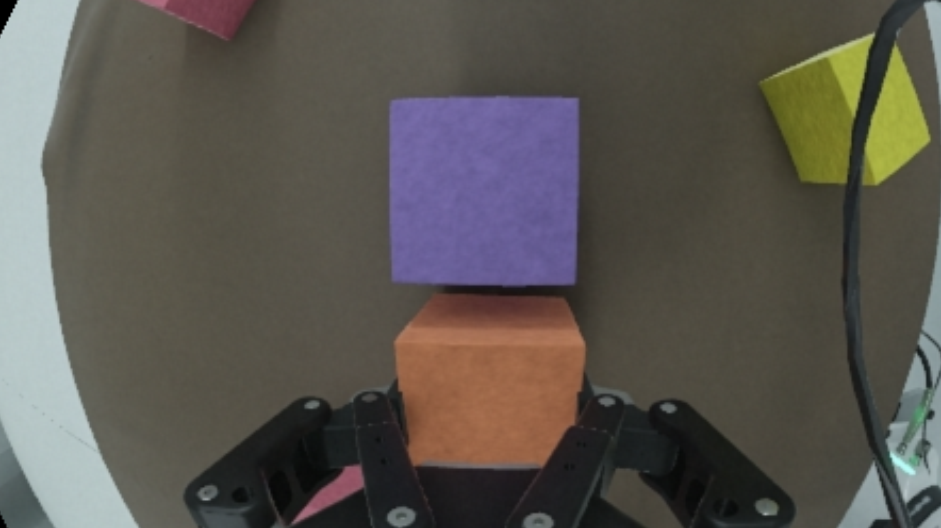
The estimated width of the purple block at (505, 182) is 6 centimetres.
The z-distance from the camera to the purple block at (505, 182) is 12 centimetres.
